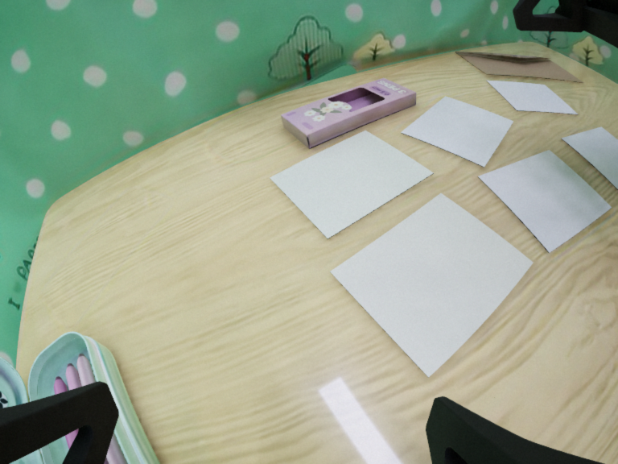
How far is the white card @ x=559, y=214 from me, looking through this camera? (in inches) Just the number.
7.6
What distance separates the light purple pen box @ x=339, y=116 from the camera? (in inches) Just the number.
11.5
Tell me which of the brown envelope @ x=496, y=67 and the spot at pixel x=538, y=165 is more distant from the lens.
brown envelope @ x=496, y=67
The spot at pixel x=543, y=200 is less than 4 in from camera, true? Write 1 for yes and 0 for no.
0
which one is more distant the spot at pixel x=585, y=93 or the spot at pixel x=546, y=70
spot at pixel x=546, y=70
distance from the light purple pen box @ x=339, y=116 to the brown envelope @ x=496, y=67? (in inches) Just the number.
12.5
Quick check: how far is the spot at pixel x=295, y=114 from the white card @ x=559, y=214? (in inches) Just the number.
10.4
